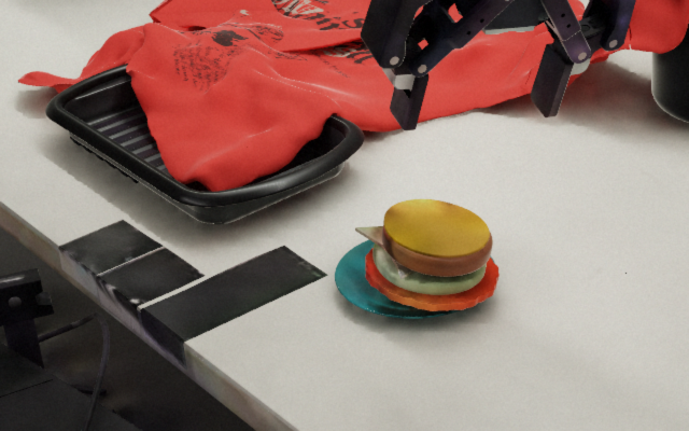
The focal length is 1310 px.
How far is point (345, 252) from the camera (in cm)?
85.1
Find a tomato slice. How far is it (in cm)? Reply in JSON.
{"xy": [451, 304], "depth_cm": 76.1}
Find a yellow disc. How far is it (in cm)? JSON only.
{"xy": [426, 223], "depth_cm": 78.1}
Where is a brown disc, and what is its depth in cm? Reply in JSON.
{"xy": [465, 268], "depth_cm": 75.7}
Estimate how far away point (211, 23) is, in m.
1.171
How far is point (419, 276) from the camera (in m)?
0.764
